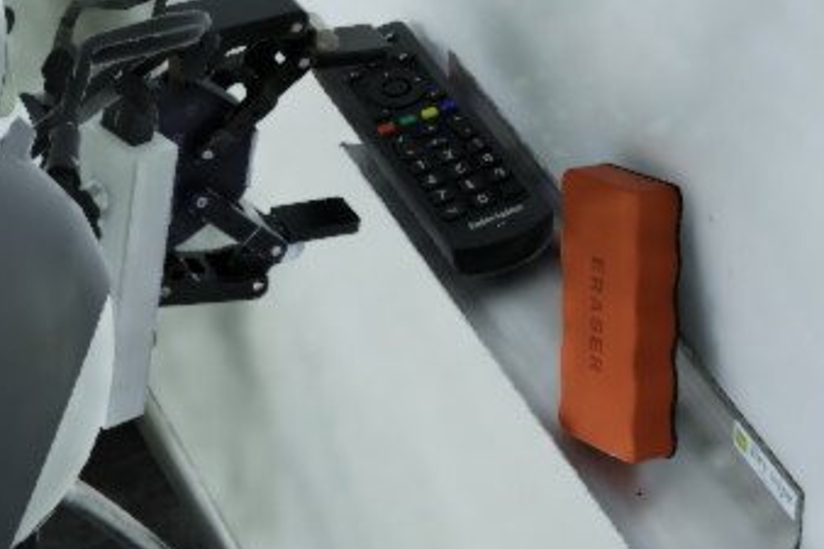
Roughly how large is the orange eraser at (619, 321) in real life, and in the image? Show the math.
Actual size ≈ 11.4 cm
Edges: (618, 458), (622, 168)
Apparent size = √((622 − 618)² + (458 − 168)²) = 290 px
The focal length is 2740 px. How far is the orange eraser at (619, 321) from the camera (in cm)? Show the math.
Distance = focal length × actual size ÷ apparent size = 2740 × 11.4 ÷ 290 = 107.7 cm
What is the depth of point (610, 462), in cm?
110.4
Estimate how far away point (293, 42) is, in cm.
117.6
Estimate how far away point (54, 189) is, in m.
0.653
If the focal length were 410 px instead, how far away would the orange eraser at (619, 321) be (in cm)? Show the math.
Distance = focal length × actual size ÷ apparent size = 410 × 11.4 ÷ 290 = 16.1 cm
